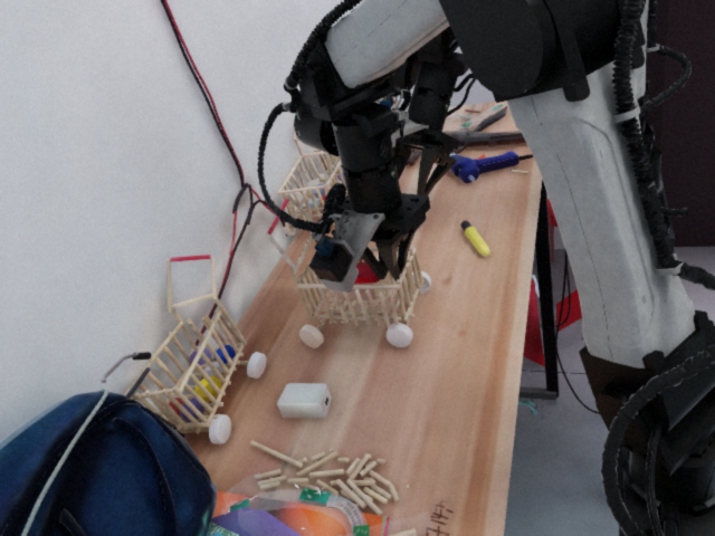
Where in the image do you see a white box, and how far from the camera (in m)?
(316, 394), 0.622 m

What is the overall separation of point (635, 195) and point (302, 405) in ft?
1.313

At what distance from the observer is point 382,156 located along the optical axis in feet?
1.905

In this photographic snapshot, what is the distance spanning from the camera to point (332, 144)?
626 millimetres

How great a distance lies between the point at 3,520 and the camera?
1.338 ft

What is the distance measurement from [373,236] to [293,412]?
212 millimetres

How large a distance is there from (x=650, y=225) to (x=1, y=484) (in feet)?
1.601

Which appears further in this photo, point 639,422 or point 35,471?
point 35,471

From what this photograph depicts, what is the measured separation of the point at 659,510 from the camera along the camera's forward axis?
0.443 meters

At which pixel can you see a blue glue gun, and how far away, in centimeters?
(467, 171), 95.7 centimeters

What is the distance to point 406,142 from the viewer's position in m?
0.822

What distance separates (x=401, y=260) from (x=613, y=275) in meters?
0.326

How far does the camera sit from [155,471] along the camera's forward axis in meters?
0.506

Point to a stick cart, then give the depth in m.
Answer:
(402, 332), 0.665 m

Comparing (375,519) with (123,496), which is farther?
(375,519)

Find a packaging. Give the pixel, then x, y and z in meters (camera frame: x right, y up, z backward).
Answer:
[261, 518], at (-0.087, -0.229, -0.525)

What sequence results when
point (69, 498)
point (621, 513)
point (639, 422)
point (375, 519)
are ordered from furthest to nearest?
point (375, 519) > point (69, 498) > point (639, 422) > point (621, 513)

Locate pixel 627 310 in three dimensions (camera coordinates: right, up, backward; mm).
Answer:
(176, -28, -374)

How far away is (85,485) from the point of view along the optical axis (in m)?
0.457

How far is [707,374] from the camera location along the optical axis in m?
0.400

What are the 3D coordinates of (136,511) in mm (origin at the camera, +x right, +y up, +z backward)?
(-186, -206, -483)
